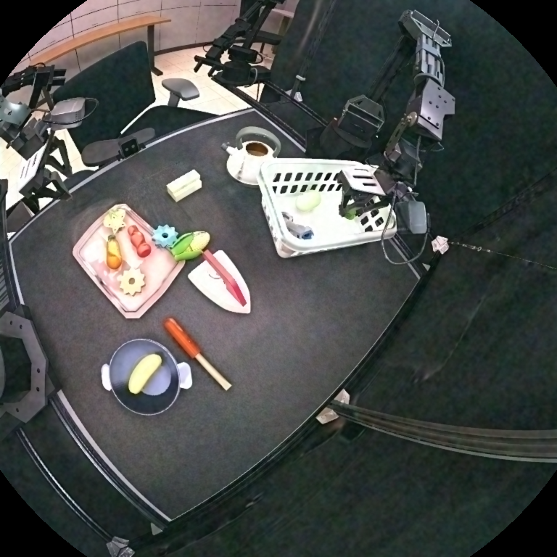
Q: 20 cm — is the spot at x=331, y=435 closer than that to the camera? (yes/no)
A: no
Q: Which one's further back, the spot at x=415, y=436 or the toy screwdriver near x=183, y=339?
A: The farther one is the toy screwdriver near x=183, y=339.
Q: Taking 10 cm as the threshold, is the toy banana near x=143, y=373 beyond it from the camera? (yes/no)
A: yes
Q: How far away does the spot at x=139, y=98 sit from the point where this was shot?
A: Depth: 69.3 cm.
